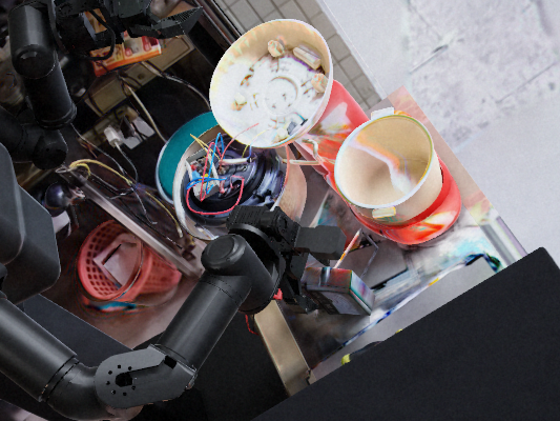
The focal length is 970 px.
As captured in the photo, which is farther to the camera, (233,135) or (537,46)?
(537,46)

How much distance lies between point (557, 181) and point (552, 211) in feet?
0.312

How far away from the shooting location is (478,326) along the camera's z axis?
1091 mm

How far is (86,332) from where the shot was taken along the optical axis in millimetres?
2083

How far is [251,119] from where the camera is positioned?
188.5cm

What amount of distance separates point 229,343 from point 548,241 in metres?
0.953

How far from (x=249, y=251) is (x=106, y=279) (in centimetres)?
167.5

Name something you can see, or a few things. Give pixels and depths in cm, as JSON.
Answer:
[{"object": "cream round container", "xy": [399, 140], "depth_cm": 184.3}, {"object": "white round container", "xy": [242, 85], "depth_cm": 192.2}]

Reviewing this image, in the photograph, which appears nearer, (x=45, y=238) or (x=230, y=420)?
(x=45, y=238)

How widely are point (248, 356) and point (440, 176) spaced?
0.888 m

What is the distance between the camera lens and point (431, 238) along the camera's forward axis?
1.762 meters

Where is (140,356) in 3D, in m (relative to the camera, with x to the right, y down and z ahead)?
(-0.196, 0.204, 1.360)

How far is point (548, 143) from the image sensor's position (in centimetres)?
288.9

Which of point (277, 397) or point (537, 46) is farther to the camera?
point (537, 46)

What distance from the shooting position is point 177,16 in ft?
5.534

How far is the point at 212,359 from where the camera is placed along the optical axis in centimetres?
250.6

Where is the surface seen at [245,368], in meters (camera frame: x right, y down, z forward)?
(-0.087, 0.398, 2.448)

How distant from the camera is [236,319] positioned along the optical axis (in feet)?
8.295
